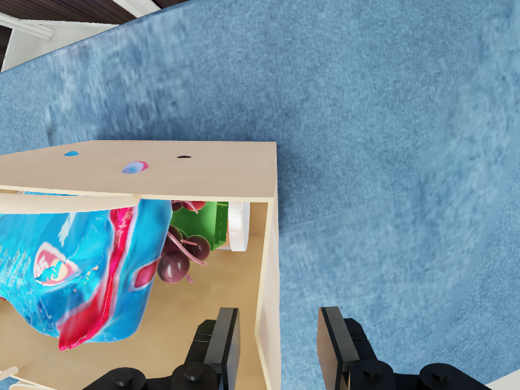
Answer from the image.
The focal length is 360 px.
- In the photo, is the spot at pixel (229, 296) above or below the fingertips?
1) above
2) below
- 1
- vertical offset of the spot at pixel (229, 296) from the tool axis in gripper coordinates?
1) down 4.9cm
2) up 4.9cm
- 1
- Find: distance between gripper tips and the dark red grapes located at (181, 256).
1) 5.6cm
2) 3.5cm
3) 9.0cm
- 3
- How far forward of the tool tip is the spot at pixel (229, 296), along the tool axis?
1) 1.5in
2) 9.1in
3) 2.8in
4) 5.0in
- 4
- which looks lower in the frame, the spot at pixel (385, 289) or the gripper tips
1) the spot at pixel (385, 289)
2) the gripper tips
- 2
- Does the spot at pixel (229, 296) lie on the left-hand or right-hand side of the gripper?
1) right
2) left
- 2
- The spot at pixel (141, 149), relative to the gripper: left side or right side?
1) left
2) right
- 1
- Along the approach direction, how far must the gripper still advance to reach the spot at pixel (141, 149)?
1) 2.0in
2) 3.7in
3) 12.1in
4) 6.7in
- 4
